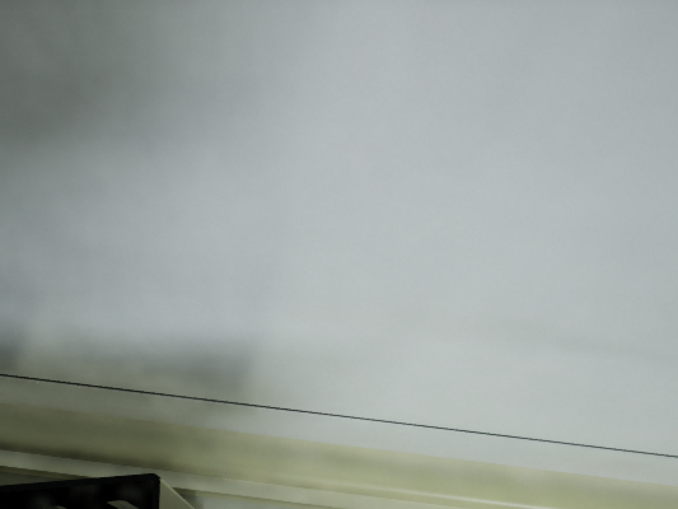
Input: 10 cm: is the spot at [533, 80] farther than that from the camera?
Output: no
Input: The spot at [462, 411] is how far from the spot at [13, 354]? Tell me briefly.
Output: Straight line: 11.8 cm.
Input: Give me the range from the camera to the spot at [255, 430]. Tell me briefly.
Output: It's 22.3 cm away.
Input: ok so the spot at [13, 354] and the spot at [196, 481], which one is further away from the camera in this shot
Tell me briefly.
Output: That's the spot at [196, 481].
